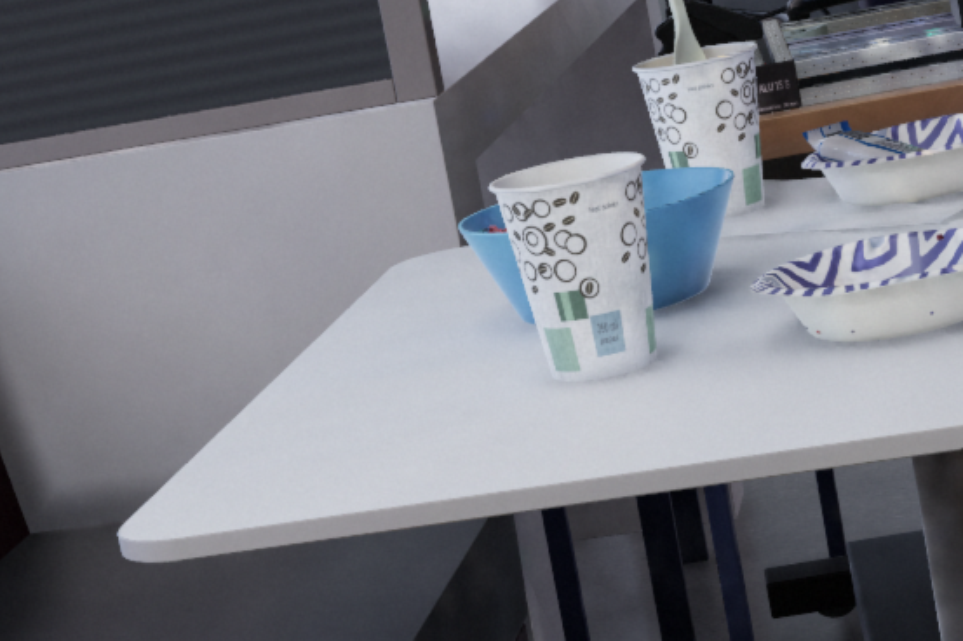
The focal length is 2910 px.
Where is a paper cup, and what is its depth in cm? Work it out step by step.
Pixel: (589, 281)
Endpoints: (522, 281), (647, 256)
Span in the image = √((647 - 522)² + (281 - 256)²) = 127 px
True span ≈ 7.1 cm
Distance = focal length × true span / span in the image = 2910 × 7.1 / 127 = 162.7 cm
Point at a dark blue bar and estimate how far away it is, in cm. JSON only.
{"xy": [740, 622], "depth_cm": 294.1}
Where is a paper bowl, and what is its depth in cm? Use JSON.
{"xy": [855, 288], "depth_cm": 154.9}
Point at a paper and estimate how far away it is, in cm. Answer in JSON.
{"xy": [810, 208], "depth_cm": 202.6}
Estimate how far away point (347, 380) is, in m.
1.76
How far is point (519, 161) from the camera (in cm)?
405.2
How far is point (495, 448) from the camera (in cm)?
150.8
